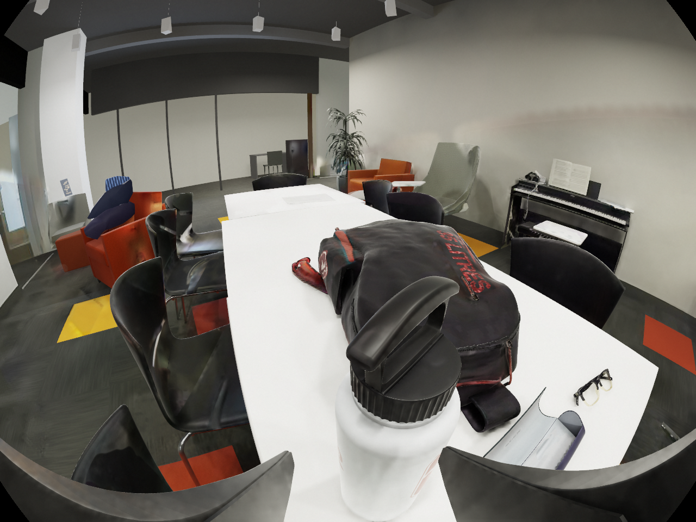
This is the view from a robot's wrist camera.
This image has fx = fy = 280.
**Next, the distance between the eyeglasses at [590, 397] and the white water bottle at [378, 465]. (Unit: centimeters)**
43.3

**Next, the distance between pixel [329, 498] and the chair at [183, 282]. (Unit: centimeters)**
131.1

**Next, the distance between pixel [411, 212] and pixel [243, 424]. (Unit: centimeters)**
132.5

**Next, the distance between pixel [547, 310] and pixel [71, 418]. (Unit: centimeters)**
207.0

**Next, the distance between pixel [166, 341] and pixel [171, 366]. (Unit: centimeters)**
9.6

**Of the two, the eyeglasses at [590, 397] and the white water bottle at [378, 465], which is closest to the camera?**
white water bottle

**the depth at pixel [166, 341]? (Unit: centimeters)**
79.0

